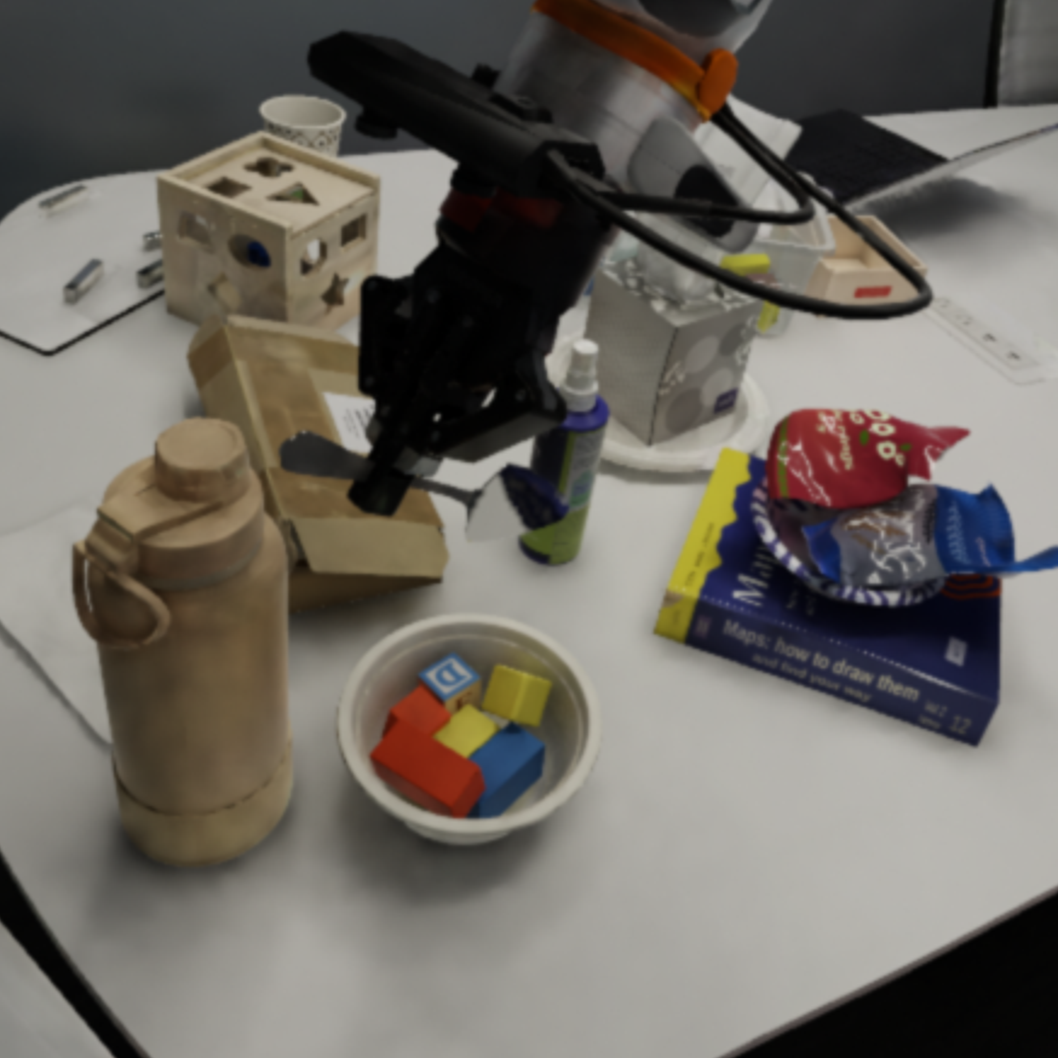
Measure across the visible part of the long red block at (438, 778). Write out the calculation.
Physical span ≈ 6.3 cm
Opposite edges: (380, 741), (474, 801)
Span in the image = sqrt((474 - 380)^2 + (801 - 741)^2) = 112 px
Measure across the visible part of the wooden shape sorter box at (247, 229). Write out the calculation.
Physical span ≈ 19.4 cm
Opposite edges: (159, 226), (377, 234)
Span in the image = sqrt((377 - 159)^2 + (234 - 226)^2) = 218 px
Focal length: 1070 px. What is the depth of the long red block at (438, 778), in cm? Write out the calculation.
Distance from the camera = focal length * physical span / span in the image = 1070 * 6.3 / 112 = 60.2 cm
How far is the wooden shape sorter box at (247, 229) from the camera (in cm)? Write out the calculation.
Distance from the camera = focal length * physical span / span in the image = 1070 * 19.4 / 218 = 95.2 cm
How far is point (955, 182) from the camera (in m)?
1.650
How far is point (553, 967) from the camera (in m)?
0.581
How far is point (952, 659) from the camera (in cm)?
75.8
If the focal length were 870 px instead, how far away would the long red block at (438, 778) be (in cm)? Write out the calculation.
Distance from the camera = focal length * physical span / span in the image = 870 * 6.3 / 112 = 48.9 cm
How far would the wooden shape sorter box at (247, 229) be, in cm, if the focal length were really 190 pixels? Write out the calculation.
Distance from the camera = focal length * physical span / span in the image = 190 * 19.4 / 218 = 16.9 cm
